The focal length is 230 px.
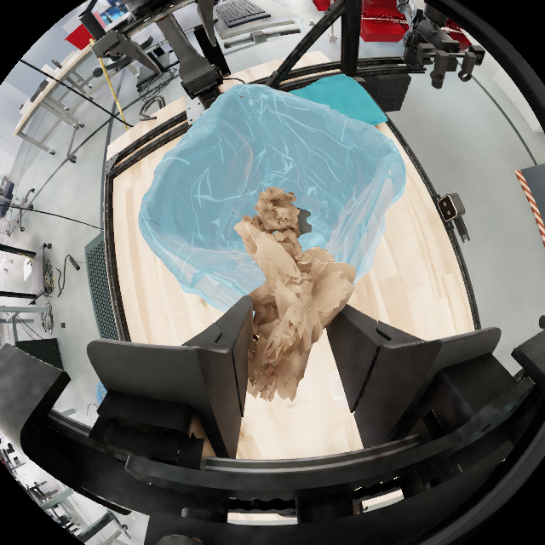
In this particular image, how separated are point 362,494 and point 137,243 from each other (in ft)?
1.86

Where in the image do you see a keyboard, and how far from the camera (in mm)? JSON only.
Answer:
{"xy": [242, 18], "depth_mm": 470}

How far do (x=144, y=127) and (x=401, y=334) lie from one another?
31.15 inches

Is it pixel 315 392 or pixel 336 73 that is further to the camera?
pixel 336 73

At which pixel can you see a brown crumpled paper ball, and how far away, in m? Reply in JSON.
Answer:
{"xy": [272, 212], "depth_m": 0.341}

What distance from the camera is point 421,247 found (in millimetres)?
360

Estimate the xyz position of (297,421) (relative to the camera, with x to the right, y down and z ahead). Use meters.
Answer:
(0.047, 0.282, 0.365)

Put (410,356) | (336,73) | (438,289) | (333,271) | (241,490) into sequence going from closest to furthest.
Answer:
(241,490), (410,356), (333,271), (438,289), (336,73)

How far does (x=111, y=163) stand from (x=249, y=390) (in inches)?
28.37

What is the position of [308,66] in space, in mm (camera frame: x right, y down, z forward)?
(97, -550, 428)

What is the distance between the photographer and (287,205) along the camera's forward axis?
1.180 feet

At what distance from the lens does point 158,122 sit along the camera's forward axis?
51.5cm

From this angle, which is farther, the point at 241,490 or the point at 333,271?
the point at 333,271

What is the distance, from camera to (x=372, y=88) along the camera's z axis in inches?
18.61

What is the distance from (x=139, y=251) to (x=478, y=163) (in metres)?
1.96

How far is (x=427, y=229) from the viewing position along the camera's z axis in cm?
36.0

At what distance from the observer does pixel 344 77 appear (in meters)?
0.39

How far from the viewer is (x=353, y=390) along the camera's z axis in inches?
2.92

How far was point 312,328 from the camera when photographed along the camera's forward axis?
0.247 ft
